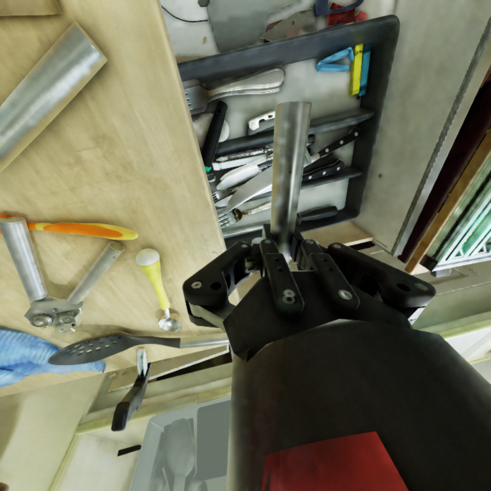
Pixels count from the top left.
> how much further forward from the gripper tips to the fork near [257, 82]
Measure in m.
Roughly 0.223 m.
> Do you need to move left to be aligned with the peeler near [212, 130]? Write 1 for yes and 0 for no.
1
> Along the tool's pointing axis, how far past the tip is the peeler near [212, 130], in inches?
The peeler near [212, 130]: 8.3 in.
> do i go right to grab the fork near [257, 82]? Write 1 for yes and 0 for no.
0
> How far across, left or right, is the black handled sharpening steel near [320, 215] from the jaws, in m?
0.160 m right to line up with the black handled sharpening steel near [320, 215].
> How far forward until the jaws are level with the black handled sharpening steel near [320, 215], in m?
Approx. 0.258 m.
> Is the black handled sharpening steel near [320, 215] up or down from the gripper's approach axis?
In the end effector's frame, pointing straight at the black handled sharpening steel near [320, 215] requires the gripper to move down.
